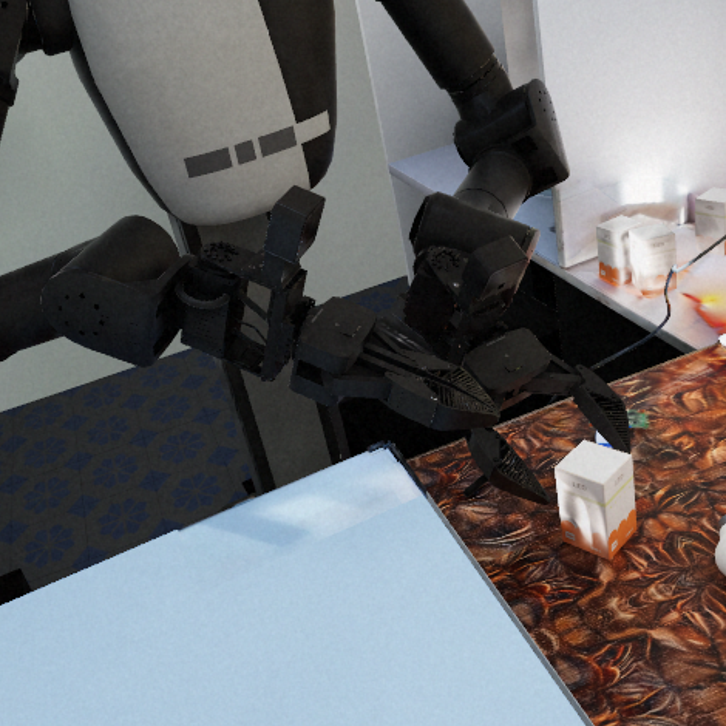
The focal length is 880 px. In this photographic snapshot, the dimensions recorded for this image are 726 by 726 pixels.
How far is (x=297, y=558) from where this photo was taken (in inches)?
29.79

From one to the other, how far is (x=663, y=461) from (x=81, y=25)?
753 millimetres

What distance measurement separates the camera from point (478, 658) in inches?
24.79

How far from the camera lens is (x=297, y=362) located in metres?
0.727

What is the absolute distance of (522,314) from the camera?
198.8 centimetres

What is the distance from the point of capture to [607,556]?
0.810m

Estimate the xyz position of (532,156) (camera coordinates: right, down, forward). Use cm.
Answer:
(20.6, -25.2, 108.3)

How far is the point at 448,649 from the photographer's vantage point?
0.642 metres

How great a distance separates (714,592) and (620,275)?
0.674 m

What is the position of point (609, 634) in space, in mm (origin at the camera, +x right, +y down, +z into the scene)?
(203, 224, 741)

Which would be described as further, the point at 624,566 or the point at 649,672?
the point at 624,566

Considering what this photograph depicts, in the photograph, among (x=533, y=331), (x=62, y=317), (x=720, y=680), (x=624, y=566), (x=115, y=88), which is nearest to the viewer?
(x=720, y=680)

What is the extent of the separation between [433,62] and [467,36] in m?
0.051

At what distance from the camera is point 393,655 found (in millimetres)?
649

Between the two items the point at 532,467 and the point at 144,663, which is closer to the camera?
the point at 144,663

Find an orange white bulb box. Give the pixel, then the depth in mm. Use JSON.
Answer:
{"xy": [618, 244], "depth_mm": 1317}

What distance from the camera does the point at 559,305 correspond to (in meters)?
1.775

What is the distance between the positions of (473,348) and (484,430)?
0.106m
